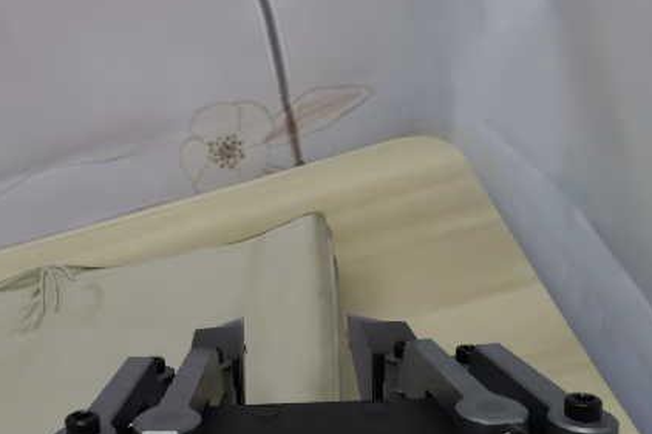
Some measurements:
* **lateral move to align with the point at <532, 339>:** 9.7 cm to the right
* **EE-frame vertical error the point at <532, 339>:** 2.4 cm down
* **depth of the point at <532, 339>:** 29.0 cm
